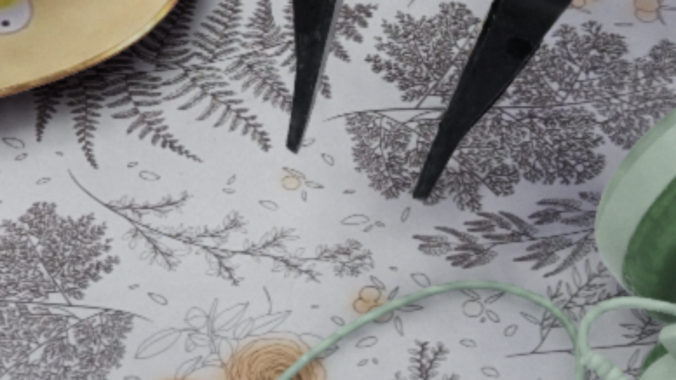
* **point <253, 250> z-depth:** 860 millimetres
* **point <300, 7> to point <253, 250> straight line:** 140 millimetres
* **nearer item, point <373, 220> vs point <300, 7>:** point <300, 7>
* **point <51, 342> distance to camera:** 835 millimetres
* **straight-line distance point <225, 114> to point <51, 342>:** 129 millimetres
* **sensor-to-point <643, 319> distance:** 844 millimetres
